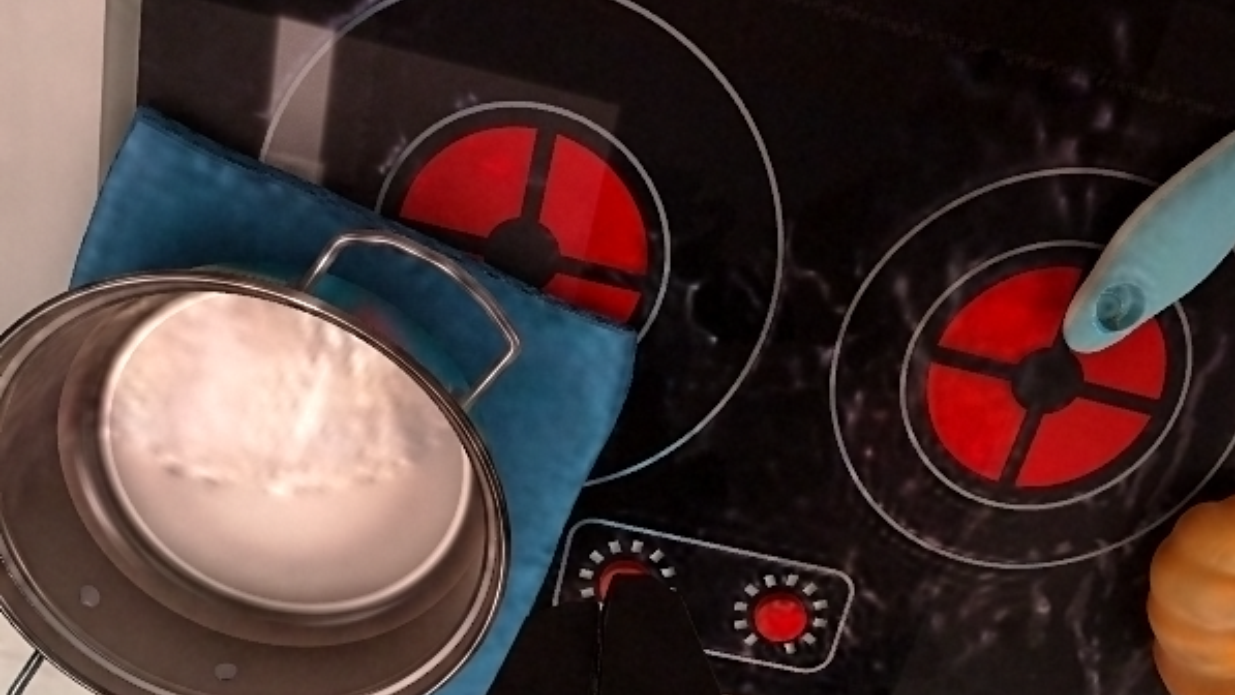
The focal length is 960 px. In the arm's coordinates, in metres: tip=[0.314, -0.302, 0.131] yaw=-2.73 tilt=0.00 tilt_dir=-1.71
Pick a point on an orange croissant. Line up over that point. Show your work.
Orange croissant: pixel (1198, 588)
Going straight down, the gripper lands at: (619, 479)
Error right in the image: about 0.122 m
Error up in the image: about -0.017 m
Image right, in the arm's axes = (cos(yaw), sin(yaw)) = (cos(-2.73), sin(-2.73)) = (-0.916, -0.400)
Image up, in the arm's axes = (-sin(yaw), cos(yaw)) = (0.400, -0.916)
Move = error right * image right + error up * image up = 0.122 * (-0.916, -0.400) + (-0.017) * (0.400, -0.916) = (-0.119, -0.033) m
New position = tip + move = (0.314, -0.302) + (-0.119, -0.033) = (0.195, -0.335) m
Distance to move = sqrt((-0.119)^2 + (-0.033)^2) = 0.123 m
Lined up already (within 0.02 m)? 0.123 >= 0.02, so no
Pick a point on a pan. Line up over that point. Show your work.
Pan: pixel (234, 439)
Going straight down, the gripper lands at: (619, 479)
Error right in the image: about -0.080 m
Error up in the image: about 0.013 m
Image right, in the arm's axes = (cos(yaw), sin(yaw)) = (cos(-2.73), sin(-2.73)) = (-0.916, -0.400)
Image up, in the arm's axes = (-sin(yaw), cos(yaw)) = (0.400, -0.916)
Move = error right * image right + error up * image up = -0.080 * (-0.916, -0.400) + 0.013 * (0.400, -0.916) = (0.078, 0.020) m
New position = tip + move = (0.314, -0.302) + (0.078, 0.020) = (0.392, -0.282) m
Distance to move = sqrt(0.078^2 + 0.020^2) = 0.081 m
Lined up already (within 0.02 m)? 0.081 >= 0.02, so no
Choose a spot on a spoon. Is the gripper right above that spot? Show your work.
Spoon: pixel (1165, 224)
Going straight down, the gripper lands at: (619, 479)
Error right in the image: about 0.105 m
Error up in the image: about 0.060 m
Image right, in the arm's axes = (cos(yaw), sin(yaw)) = (cos(-2.73), sin(-2.73)) = (-0.916, -0.400)
Image up, in the arm's axes = (-sin(yaw), cos(yaw)) = (0.400, -0.916)
Move = error right * image right + error up * image up = 0.105 * (-0.916, -0.400) + 0.060 * (0.400, -0.916) = (-0.072, -0.097) m
New position = tip + move = (0.314, -0.302) + (-0.072, -0.097) = (0.242, -0.399) m
Distance to move = sqrt((-0.072)^2 + (-0.097)^2) = 0.121 m
Lined up (within 0.02 m)? 0.121 >= 0.02, so no
